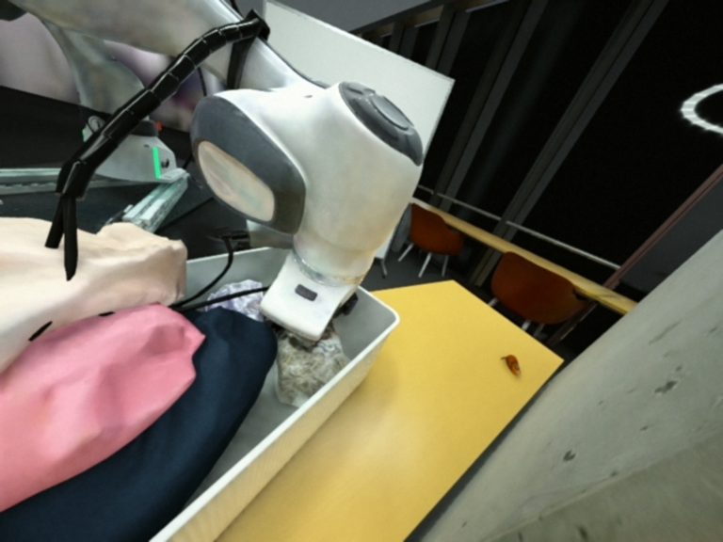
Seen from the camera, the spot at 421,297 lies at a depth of 77.3 cm.
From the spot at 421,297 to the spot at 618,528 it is 69.1 cm.
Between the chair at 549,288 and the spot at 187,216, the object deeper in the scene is the chair at 549,288.
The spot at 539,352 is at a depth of 69.7 cm.
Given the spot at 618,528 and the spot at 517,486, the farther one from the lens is the spot at 517,486.
